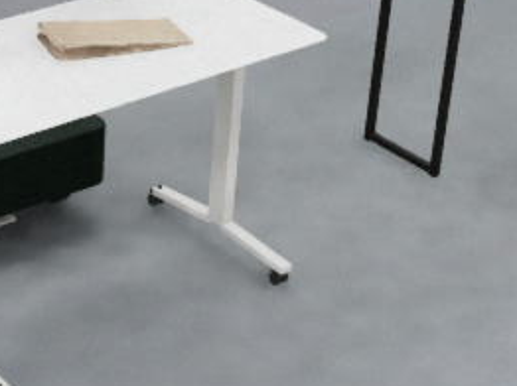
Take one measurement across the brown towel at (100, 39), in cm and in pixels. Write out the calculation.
Physical size ~ 40.4 cm
Edge pixels: (39, 41), (188, 37)
Size in pixels = sqrt((188 - 39)**2 + (41 - 37)**2) = 149 px
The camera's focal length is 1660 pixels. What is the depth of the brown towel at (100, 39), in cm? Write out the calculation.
Depth = focal length * physical size / size in pixels = 1660 * 40.4 / 149 = 450.1 cm
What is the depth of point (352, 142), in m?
5.786
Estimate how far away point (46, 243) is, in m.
5.043
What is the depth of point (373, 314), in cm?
482.6
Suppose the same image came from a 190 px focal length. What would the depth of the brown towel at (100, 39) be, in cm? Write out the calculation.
Depth = focal length * physical size / size in pixels = 190 * 40.4 / 149 = 51.5 cm
